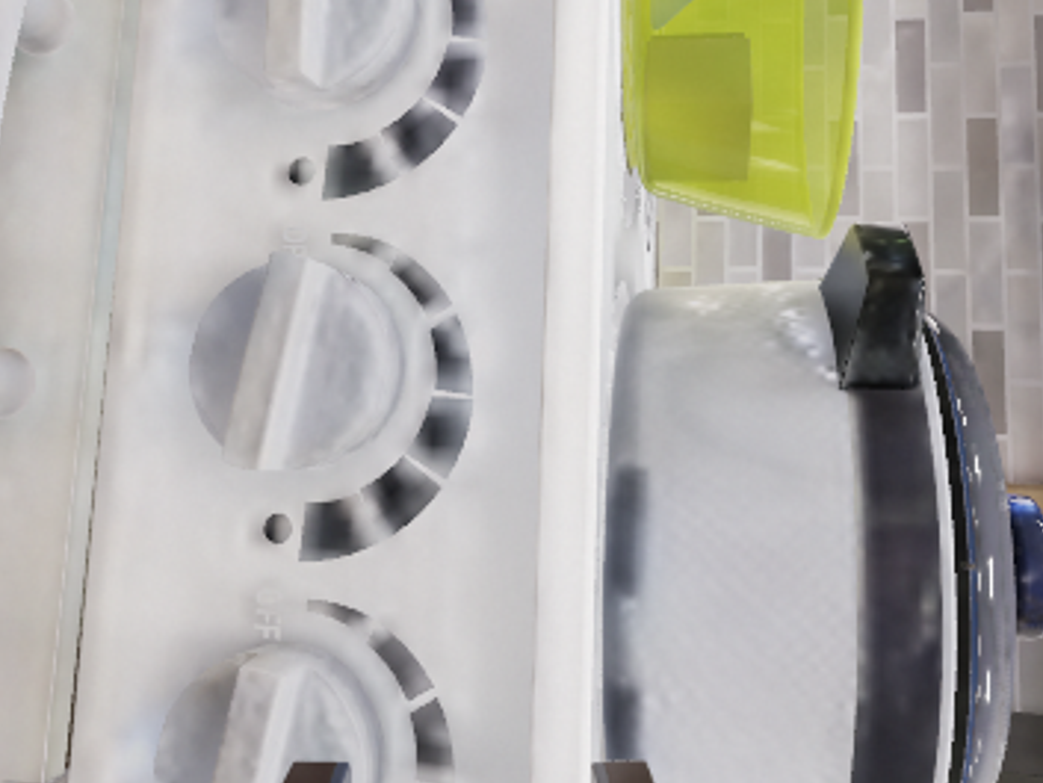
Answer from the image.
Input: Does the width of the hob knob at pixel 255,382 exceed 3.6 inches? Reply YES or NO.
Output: NO.
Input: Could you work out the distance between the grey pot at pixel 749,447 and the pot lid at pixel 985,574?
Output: 1.8 inches.
